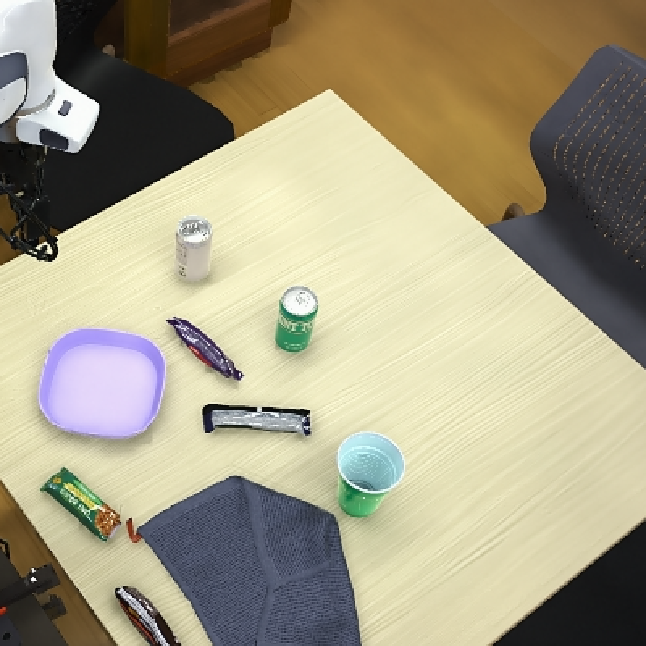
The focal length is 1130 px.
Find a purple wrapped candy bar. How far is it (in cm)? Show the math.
Pixel: (205, 348)
Edge pixels: (172, 316), (234, 379)
Span in the image = √((234 − 172)² + (379 − 316)²) = 88 px
Actual span ≈ 14.2 cm
Distance from the camera = focal length × actual span / span in the image = 1130 × 14.2 / 88 = 182.3 cm
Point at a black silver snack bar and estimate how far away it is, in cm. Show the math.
Pixel: (230, 412)
Edge pixels: (203, 417), (309, 421)
Span in the image = √((309 − 203)² + (421 − 417)²) = 106 px
Actual span ≈ 15.6 cm
Distance from the camera = focal length × actual span / span in the image = 1130 × 15.6 / 106 = 166.3 cm
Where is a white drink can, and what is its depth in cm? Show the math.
Pixel: (196, 268)
Edge pixels: (190, 280), (195, 215)
Span in the image = √((195 − 190)² + (280 − 215)²) = 65 px
Actual span ≈ 10.8 cm
Distance from the camera = focal length × actual span / span in the image = 1130 × 10.8 / 65 = 187.8 cm
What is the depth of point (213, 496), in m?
1.598
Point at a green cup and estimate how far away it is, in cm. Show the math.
Pixel: (369, 474)
Edge pixels: (339, 474), (403, 474)
Span in the image = 403 − 339 = 64 px
Actual span ≈ 8.9 cm
Distance from the camera = focal length × actual span / span in the image = 1130 × 8.9 / 64 = 157.1 cm
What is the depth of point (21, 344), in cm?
174.2
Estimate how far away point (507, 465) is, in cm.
163.8
